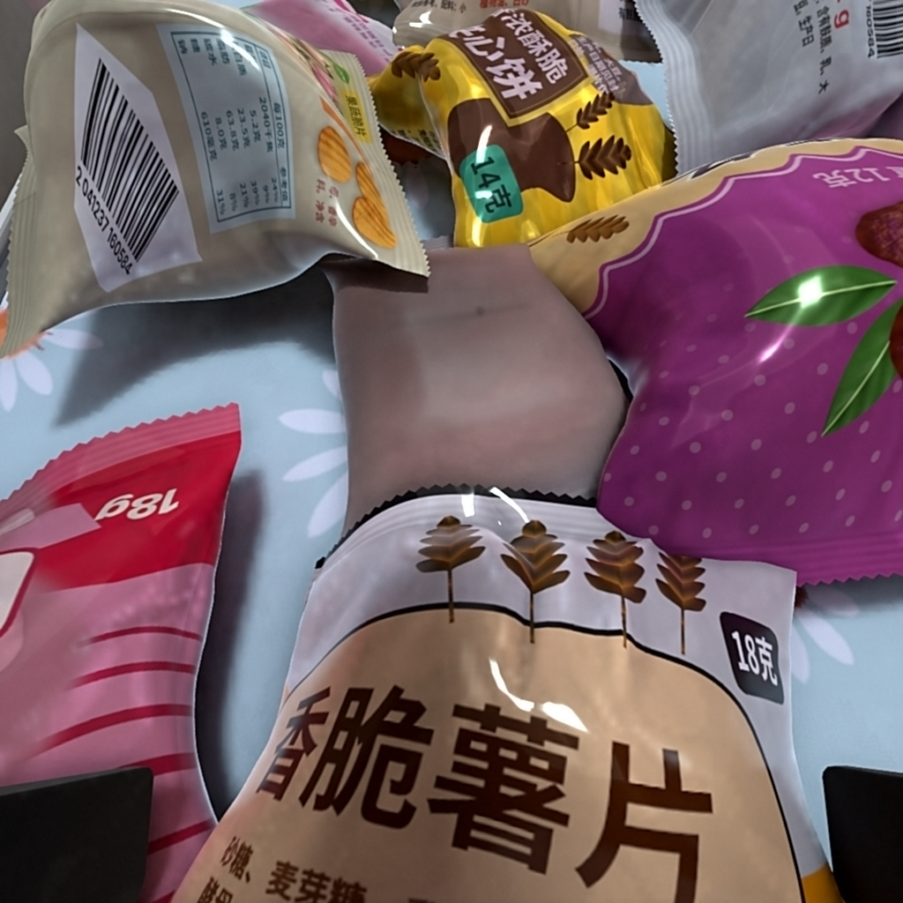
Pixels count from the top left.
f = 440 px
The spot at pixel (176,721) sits 2.1 in from the gripper's fingertips.
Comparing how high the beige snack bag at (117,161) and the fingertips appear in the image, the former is higher.
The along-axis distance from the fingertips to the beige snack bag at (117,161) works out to 1.0 in.
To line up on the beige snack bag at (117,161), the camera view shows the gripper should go up.
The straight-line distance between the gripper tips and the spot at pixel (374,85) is 7.9 in.
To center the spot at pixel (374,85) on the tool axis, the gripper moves 1.2 in to the left and 7.3 in up.
